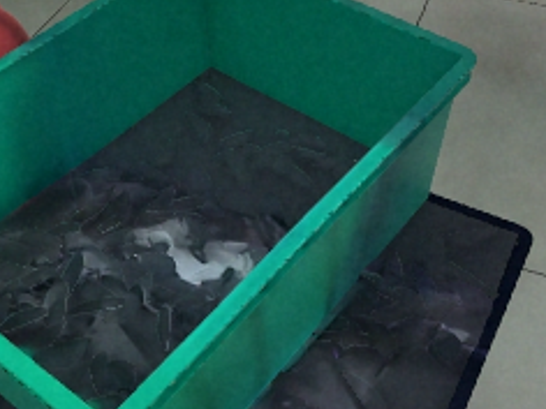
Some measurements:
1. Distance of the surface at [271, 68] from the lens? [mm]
1031 millimeters.
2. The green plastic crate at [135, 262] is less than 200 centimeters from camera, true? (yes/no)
Yes.
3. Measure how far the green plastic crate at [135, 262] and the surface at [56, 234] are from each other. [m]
0.10 meters.
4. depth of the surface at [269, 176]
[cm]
97 centimeters.
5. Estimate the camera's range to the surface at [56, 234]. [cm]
89 centimeters.
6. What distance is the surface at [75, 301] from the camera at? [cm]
83 centimeters.
